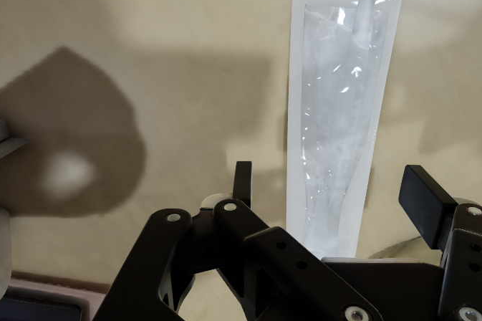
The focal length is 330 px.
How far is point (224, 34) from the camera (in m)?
0.166
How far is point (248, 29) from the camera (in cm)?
16.6
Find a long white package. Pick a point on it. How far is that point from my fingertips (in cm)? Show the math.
Where the fingertips would meet: pixel (323, 173), depth: about 17.2 cm
Long white package: pixel (324, 190), depth: about 18.3 cm
Forward = object depth - fingertip depth = 18.3 - 17.2 = 1.1 cm
Right of the fingertips: about 0.2 cm
Down from the fingertips: about 1.0 cm
Straight-line distance = sqrt(forward^2 + right^2 + down^2) = sqrt(1.1^2 + 0.2^2 + 1.0^2) = 1.5 cm
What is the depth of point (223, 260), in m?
0.117
